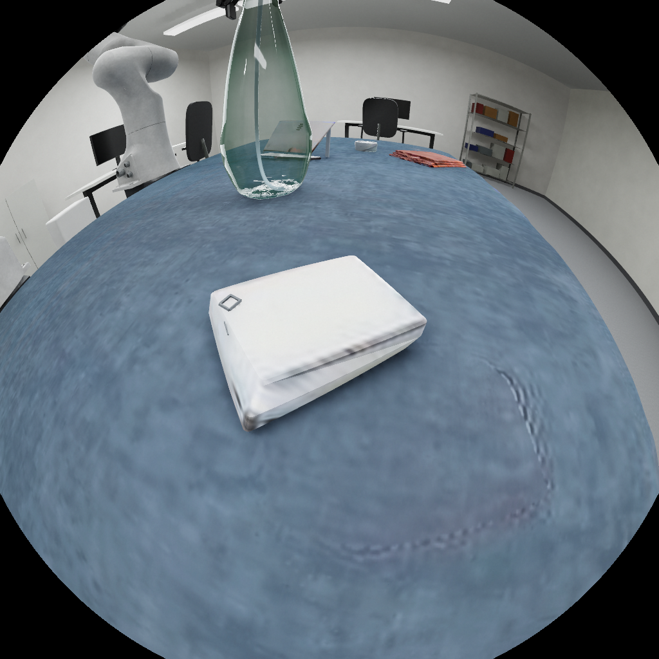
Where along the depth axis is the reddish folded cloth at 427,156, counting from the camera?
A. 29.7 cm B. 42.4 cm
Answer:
B. 42.4 cm
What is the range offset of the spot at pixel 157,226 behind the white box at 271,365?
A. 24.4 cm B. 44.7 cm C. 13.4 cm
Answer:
C. 13.4 cm
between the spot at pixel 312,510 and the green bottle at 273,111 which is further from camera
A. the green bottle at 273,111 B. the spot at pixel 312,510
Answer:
A. the green bottle at 273,111
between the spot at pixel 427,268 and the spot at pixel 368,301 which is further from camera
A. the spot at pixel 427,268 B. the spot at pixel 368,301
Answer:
A. the spot at pixel 427,268
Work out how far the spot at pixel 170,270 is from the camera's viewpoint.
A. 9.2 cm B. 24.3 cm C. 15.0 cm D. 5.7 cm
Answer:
C. 15.0 cm
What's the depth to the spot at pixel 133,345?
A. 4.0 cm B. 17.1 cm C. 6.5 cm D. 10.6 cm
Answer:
D. 10.6 cm
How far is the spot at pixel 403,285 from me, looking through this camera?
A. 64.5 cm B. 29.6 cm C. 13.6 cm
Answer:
C. 13.6 cm
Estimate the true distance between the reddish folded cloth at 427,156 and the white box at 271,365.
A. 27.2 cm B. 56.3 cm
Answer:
B. 56.3 cm
